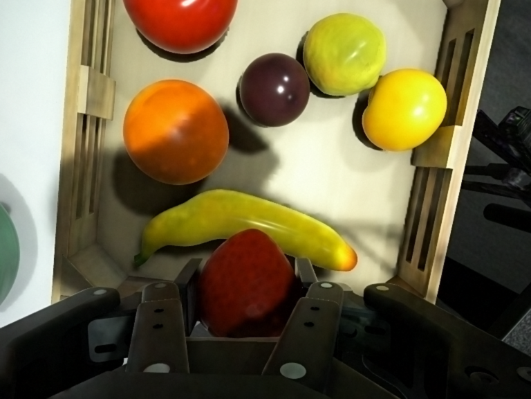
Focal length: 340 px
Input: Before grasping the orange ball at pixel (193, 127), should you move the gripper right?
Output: No
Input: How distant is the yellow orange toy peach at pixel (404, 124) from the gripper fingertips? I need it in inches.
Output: Right now, the yellow orange toy peach at pixel (404, 124) is 6.2 inches from the gripper tips.
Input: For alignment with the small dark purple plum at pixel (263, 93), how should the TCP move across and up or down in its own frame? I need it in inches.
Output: Aligning the claw with the small dark purple plum at pixel (263, 93) in the end effector's frame takes 0.3 inches right and 4.0 inches up.
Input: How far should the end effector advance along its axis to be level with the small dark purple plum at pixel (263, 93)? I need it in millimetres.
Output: The forward distance from the fingertips along the gripper's pointing direction to the small dark purple plum at pixel (263, 93) is 75 millimetres.
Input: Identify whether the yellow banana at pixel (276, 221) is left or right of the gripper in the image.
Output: To center on the yellow banana at pixel (276, 221), the arm must translate right.
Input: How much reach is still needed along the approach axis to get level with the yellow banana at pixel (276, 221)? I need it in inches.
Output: The yellow banana at pixel (276, 221) lies ahead of the gripper tips, along the gripper axis, by 3.5 inches.
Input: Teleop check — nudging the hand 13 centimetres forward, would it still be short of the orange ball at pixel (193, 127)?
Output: No
